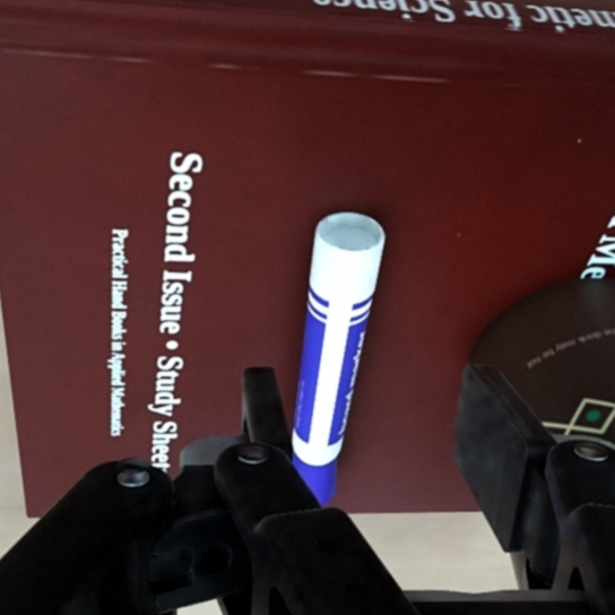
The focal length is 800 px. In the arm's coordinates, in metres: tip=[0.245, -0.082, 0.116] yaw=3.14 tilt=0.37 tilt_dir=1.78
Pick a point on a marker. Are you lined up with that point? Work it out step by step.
Marker: pixel (317, 422)
Where the gripper would land: (309, 215)
Offset right in the image: about 0.006 m
Offset up in the image: about -0.068 m
Image right, in the arm's axes = (cos(yaw), sin(yaw)) = (cos(3.14), sin(3.14)) = (-1.000, 0.002)
Image up, in the arm's axes = (-sin(yaw), cos(yaw)) = (-0.002, -1.000)
Move = offset right * image right + offset up * image up = 0.006 * (-1.000, 0.002) + (-0.068) * (-0.002, -1.000) = (-0.006, 0.068) m
Target = tip + move = (0.245, -0.082) + (-0.006, 0.068) = (0.239, -0.014) m
Length of the move = sqrt((-0.006)^2 + 0.068^2) = 0.068 m
Lined up (within 0.02 m)? 0.068 >= 0.02, so no
